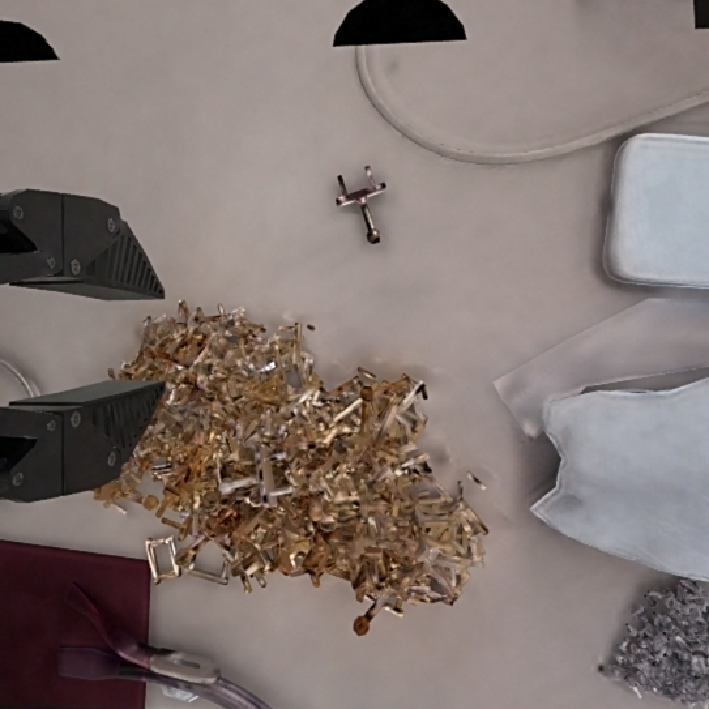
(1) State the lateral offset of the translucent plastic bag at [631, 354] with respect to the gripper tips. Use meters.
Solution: Right by 0.231 m.
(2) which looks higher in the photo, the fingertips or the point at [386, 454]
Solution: The fingertips.
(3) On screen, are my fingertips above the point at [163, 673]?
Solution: Yes.
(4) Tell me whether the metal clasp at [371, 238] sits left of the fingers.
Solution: No.
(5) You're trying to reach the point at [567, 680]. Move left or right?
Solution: Right.
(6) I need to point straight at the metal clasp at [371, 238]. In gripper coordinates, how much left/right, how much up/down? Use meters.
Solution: Right by 0.106 m, then up by 0.052 m.
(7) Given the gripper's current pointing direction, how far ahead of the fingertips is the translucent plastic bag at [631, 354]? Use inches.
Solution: 1.8 in.
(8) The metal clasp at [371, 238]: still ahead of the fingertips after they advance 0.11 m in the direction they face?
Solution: No.
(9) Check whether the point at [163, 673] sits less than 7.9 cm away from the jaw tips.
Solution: No.
